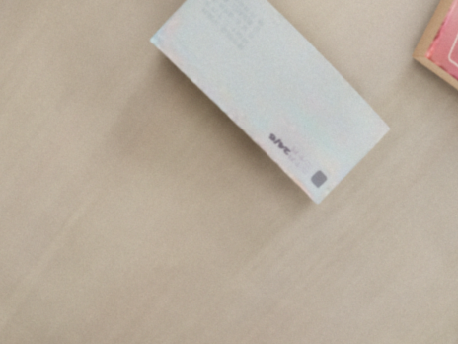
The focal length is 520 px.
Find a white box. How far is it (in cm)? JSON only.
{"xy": [253, 44], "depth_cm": 26.2}
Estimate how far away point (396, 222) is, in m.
0.347
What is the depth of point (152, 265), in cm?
35.5
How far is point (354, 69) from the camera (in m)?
0.322
